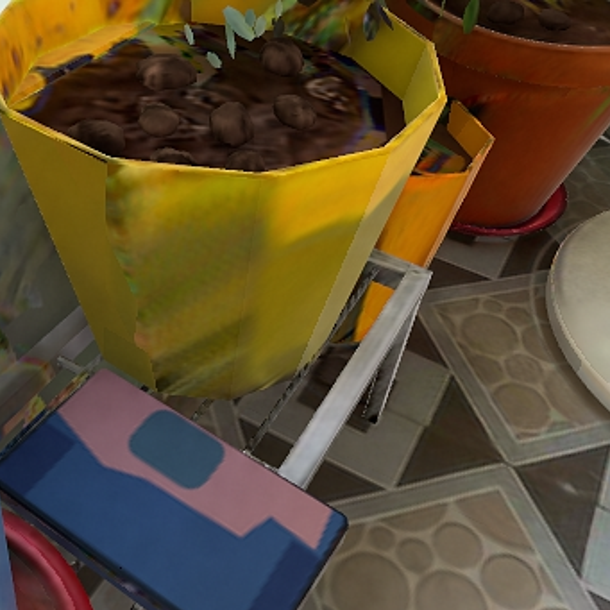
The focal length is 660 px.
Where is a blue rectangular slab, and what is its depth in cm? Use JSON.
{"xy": [172, 514], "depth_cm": 29.7}
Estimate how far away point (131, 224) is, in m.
0.253
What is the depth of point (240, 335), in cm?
31.2
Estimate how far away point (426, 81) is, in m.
0.300
